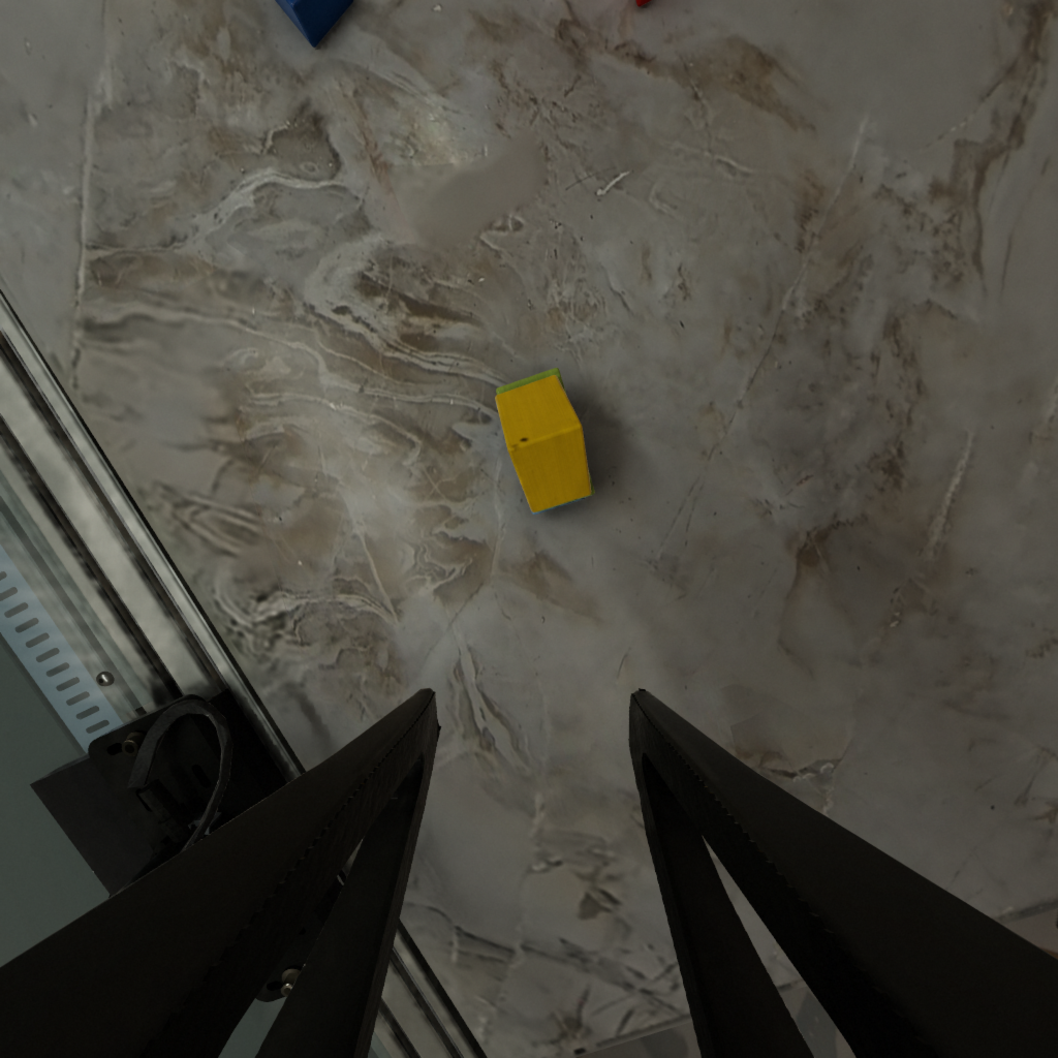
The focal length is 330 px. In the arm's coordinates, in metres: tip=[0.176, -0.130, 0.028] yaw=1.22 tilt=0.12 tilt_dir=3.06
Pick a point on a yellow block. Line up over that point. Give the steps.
Yellow block: at (543, 431)
Going straight down, the gripper lands at: (535, 578)
Gap right in the image: about 0.004 m
Gap up in the image: about 0.073 m
Image right, in the arm's axes = (cos(yaw), sin(yaw)) = (cos(1.22), sin(1.22)) = (0.344, 0.939)
Image up, in the arm's axes = (-sin(yaw), cos(yaw)) = (-0.939, 0.344)
Move = gap right * image right + gap up * image up = 0.004 * (0.344, 0.939) + 0.073 * (-0.939, 0.344) = (-0.067, 0.029) m
New position = tip + move = (0.176, -0.130) + (-0.067, 0.029) = (0.109, -0.101) m
Length of the move = sqrt((-0.067)^2 + 0.029^2) = 0.073 m
Lined up already (within 0.02 m)? 0.073 >= 0.02, so no
